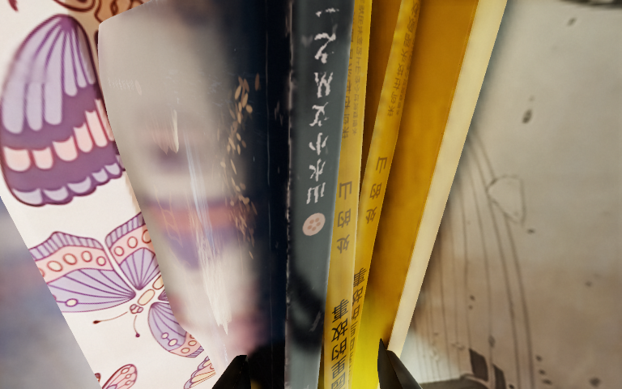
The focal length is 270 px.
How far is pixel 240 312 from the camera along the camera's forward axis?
8.4 cm

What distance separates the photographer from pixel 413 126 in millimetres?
64

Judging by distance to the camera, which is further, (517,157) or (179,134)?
(179,134)

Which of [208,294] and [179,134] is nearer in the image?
[179,134]

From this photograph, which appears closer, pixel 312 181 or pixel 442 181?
pixel 312 181

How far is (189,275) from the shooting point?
151 millimetres

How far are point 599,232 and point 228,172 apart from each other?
0.079 metres

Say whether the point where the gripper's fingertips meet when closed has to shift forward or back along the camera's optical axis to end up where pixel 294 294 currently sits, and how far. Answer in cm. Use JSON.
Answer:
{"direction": "back", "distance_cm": 3.7}

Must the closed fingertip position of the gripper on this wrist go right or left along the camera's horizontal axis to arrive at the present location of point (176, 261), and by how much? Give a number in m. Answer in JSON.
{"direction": "left", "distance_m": 0.082}

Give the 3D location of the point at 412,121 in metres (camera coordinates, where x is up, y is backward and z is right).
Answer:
(0.018, -0.064, 0.025)

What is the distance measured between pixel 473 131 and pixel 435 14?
0.029m

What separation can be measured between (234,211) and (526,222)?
0.231 feet

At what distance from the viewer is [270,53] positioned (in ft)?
0.132

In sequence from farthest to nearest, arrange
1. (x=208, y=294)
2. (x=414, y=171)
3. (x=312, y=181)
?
1. (x=208, y=294)
2. (x=414, y=171)
3. (x=312, y=181)

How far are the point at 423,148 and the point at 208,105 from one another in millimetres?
52

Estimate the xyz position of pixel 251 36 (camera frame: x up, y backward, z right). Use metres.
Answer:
(0.025, -0.043, -0.010)

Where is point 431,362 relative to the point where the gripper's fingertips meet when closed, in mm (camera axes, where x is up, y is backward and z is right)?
(-1, -4, 43)

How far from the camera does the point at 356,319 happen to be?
0.291 feet

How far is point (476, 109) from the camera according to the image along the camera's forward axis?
0.065m

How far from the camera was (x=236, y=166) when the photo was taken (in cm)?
6.0

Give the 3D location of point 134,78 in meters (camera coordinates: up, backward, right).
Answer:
(0.044, -0.101, -0.067)

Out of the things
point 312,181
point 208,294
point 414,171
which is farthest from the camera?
point 208,294

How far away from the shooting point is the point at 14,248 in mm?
160

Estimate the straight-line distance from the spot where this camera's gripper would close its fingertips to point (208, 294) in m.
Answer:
0.058

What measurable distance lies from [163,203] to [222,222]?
0.257ft

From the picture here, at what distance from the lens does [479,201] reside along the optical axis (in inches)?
2.74
